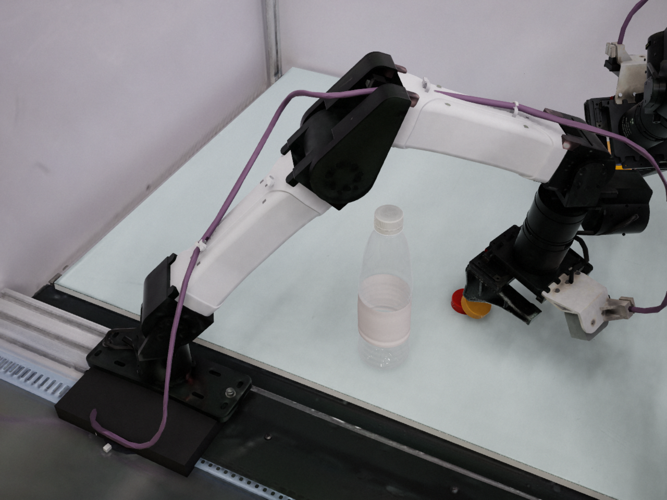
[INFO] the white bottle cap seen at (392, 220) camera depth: 81 centimetres
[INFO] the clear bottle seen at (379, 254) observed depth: 83 centimetres
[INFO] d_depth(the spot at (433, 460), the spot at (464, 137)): 12 centimetres
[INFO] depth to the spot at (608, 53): 102 centimetres
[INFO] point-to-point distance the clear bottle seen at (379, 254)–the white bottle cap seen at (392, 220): 4 centimetres
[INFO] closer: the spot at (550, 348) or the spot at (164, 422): the spot at (164, 422)
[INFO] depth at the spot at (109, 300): 105 centimetres
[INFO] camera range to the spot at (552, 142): 74 centimetres
